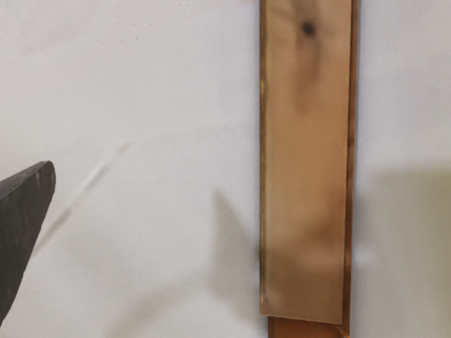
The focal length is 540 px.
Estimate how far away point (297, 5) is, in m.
0.205
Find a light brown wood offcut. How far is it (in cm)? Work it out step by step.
Location: (296, 140)
Endpoints: (259, 139), (347, 139)
Span in pixels = 347 - 259 = 88 px
Actual span ≈ 3.4 cm
Depth = focal length × actual span / span in pixels = 540 × 3.4 / 88 = 20.9 cm
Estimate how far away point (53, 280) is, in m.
0.284
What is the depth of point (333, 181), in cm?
21.5
